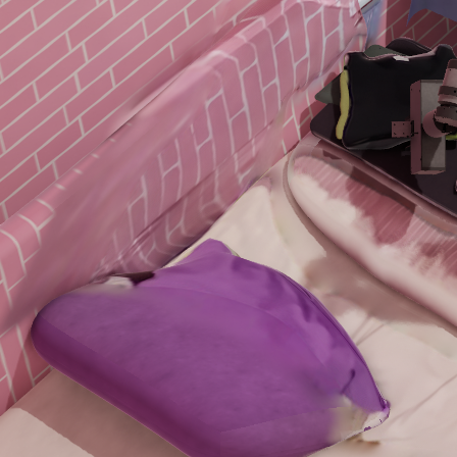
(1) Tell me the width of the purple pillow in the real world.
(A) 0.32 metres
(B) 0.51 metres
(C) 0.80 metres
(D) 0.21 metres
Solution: B
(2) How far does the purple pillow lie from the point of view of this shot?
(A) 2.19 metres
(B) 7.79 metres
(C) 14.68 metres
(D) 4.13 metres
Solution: D
